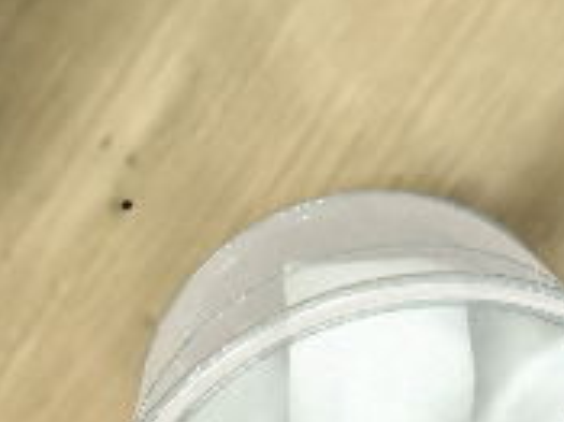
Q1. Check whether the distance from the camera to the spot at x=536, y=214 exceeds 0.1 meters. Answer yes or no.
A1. yes

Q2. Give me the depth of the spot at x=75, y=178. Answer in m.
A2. 0.187 meters or so.

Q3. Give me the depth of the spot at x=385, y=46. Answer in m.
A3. It's roughly 0.184 meters from the lens.

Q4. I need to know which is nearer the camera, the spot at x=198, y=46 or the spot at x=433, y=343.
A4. The spot at x=433, y=343, I think.

